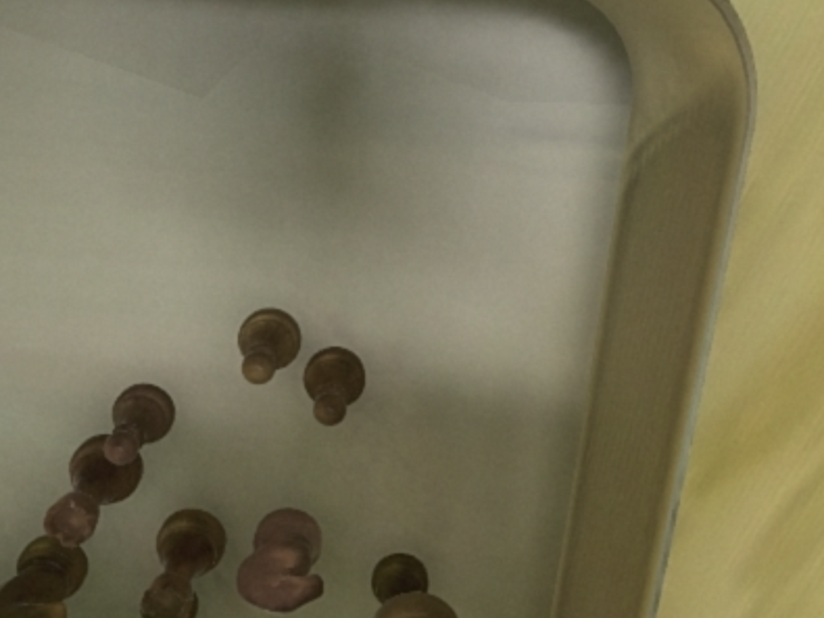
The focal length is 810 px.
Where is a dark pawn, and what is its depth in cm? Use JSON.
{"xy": [259, 341], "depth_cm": 16.2}
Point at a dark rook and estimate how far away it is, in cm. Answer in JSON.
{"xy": [188, 533], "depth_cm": 17.8}
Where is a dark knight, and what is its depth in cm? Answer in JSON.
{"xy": [32, 606], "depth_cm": 16.9}
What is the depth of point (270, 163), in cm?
16.2
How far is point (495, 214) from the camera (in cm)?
16.4
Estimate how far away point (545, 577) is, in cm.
18.8
